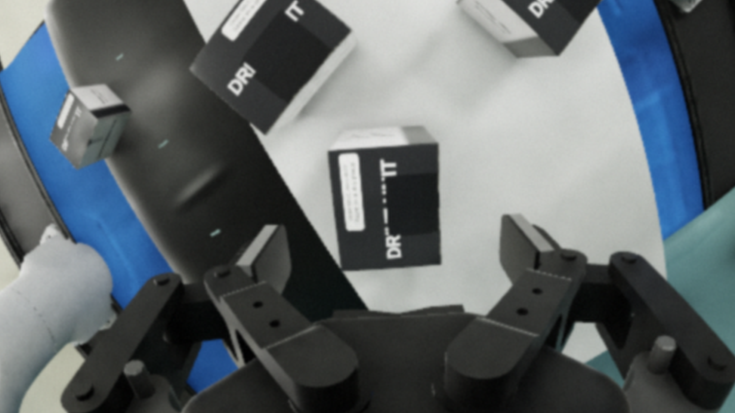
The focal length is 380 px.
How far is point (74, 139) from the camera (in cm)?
25.2
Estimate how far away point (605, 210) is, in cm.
22.6
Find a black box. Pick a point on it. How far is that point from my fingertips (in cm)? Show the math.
Where the fingertips would meet: pixel (394, 237), depth ~ 15.2 cm
Black box: pixel (394, 165), depth ~ 15.8 cm
Forward = object depth - fingertip depth = 15.8 - 15.2 = 0.6 cm
Right of the fingertips ~ 0.0 cm
Down from the fingertips ~ -2.9 cm
Straight-line distance = sqrt(forward**2 + right**2 + down**2) = sqrt(0.6**2 + 0.0**2 + (-2.9)**2) = 3.0 cm
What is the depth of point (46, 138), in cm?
37.7
